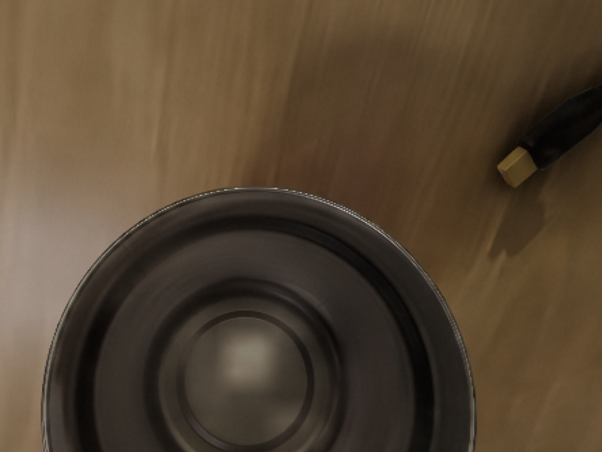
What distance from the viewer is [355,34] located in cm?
18.2

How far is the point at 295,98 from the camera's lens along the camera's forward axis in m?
0.18

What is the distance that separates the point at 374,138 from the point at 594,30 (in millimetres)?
89

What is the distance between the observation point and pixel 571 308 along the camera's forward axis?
230mm

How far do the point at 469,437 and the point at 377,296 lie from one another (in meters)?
0.04

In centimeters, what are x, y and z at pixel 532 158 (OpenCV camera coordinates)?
(8.7, -2.5, 19.7)

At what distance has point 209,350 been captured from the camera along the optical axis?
16.4 centimetres

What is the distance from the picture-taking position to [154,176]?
18.4 centimetres

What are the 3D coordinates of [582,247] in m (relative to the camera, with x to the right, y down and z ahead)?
(0.119, 0.011, 0.222)

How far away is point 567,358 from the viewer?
0.783 feet

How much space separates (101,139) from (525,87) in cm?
17.3

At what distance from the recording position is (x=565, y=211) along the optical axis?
8.49 inches

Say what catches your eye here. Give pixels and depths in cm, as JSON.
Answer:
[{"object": "black cable", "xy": [598, 106], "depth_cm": 18.9}, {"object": "red mug", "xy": [245, 316], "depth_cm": 17.1}]

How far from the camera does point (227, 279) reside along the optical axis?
0.553 feet

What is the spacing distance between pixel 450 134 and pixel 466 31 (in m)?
0.04
